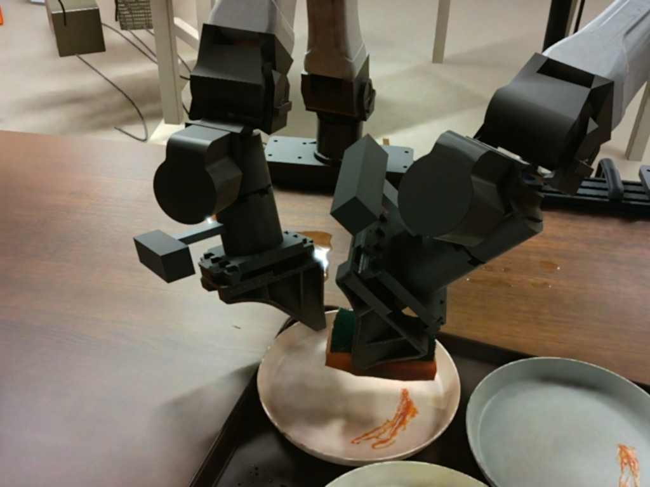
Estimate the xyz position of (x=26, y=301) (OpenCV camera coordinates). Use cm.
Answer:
(-31.8, 6.2, 77.9)

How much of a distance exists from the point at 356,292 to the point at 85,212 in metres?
0.493

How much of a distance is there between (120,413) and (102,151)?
1.622 feet

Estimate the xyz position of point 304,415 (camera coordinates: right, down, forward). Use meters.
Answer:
(-0.019, 0.155, 0.655)

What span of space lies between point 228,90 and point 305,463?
1.051ft

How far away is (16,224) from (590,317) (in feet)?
2.225

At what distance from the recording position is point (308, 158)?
0.969m

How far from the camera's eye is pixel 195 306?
2.558ft

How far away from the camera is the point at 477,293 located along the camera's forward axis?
80.8cm

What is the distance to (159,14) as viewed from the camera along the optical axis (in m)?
2.453

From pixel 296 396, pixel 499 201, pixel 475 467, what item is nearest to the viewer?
pixel 499 201

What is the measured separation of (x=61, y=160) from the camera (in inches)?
40.10

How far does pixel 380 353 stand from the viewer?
0.620m

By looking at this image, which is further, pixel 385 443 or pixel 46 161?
pixel 46 161

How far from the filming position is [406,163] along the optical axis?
963mm

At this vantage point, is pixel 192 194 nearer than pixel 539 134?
No

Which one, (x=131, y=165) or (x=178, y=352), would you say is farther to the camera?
(x=131, y=165)

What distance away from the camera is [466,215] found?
1.524 feet

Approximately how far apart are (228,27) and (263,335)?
0.307 meters

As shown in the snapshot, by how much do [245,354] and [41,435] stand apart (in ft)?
0.653

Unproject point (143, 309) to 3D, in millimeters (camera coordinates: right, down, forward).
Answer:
(-192, 70, 774)

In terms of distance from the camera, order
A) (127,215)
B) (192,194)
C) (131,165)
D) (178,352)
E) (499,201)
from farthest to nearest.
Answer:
1. (131,165)
2. (127,215)
3. (178,352)
4. (192,194)
5. (499,201)

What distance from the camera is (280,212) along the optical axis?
3.045ft
